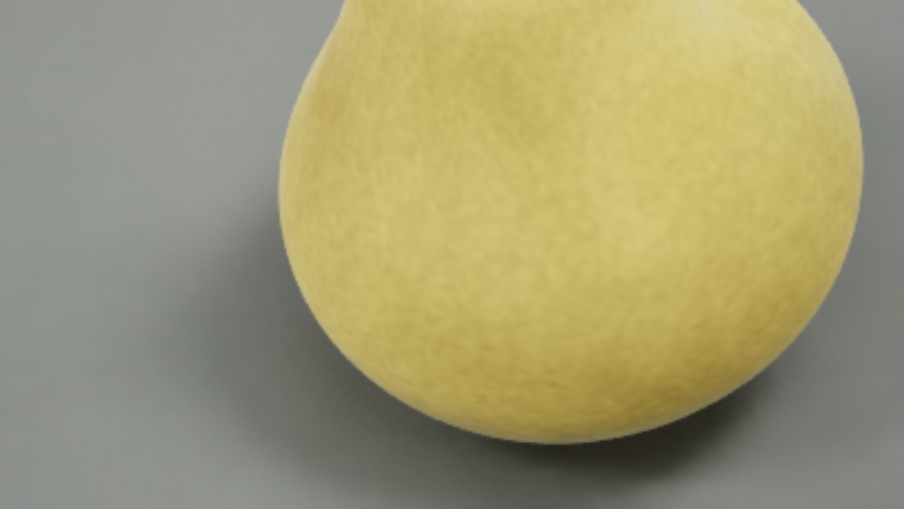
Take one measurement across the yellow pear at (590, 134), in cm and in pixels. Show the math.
Real size ~ 7.2 cm
Edges: (302, 90), (861, 176)
Size in pixels = sqrt((861 - 302)**2 + (176 - 90)**2) = 566 px
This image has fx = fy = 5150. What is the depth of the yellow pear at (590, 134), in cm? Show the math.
Distance from the camera = focal length * real size / size in pixels = 5150 * 7.2 / 566 = 65.5 cm
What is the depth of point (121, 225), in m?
0.71
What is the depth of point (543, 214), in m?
0.64
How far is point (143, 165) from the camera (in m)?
0.72
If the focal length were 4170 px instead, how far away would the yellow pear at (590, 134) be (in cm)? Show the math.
Distance from the camera = focal length * real size / size in pixels = 4170 * 7.2 / 566 = 53.0 cm
